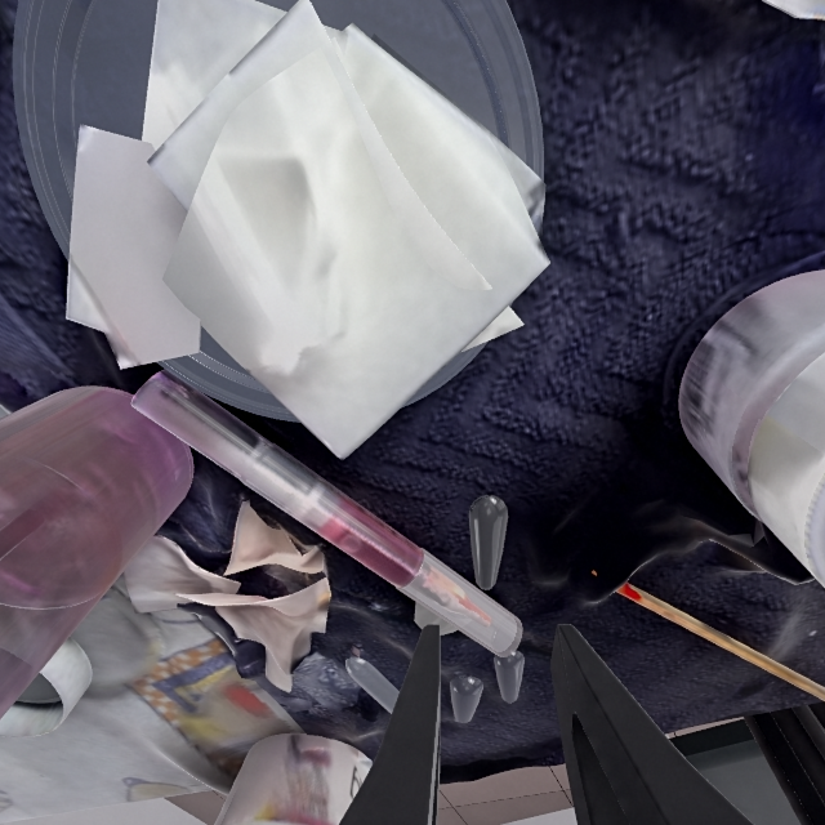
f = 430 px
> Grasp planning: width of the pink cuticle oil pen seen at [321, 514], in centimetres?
It measures about 1.2 cm.
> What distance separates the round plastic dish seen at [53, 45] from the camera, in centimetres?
It's about 7.6 cm away.
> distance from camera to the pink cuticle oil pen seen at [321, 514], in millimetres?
I'd say 110 mm.
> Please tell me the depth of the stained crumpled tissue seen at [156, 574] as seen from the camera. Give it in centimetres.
Around 12.3 cm.
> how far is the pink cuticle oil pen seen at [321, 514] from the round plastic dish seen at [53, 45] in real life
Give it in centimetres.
10.4 cm
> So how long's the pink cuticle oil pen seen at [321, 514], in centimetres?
It measures roughly 8.1 cm.
